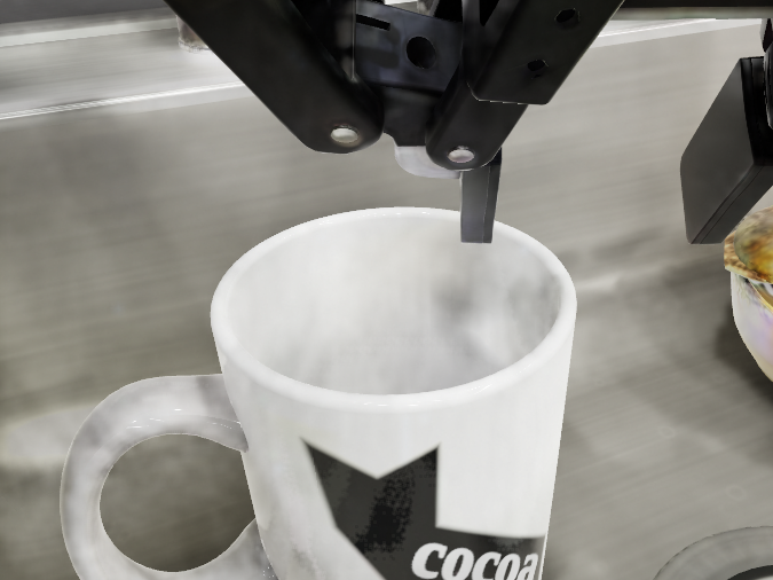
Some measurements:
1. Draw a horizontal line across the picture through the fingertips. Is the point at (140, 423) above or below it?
The point at (140, 423) appears below the fingertips in the picture.
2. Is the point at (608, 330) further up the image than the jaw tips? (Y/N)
N.
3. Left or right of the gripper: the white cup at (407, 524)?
Confirmed: left.
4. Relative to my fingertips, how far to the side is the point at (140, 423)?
Looks like 98 mm left.
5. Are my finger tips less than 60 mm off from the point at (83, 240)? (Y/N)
N
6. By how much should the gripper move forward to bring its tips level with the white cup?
18 mm along the approach axis.
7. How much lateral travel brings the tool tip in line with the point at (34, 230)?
From here, 154 mm left.
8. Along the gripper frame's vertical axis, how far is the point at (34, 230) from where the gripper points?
In the end effector's frame, the vertical correction needed to align with the point at (34, 230) is 18 mm up.
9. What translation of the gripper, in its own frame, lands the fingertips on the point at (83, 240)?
Go 143 mm left, 19 mm up and 59 mm forward.
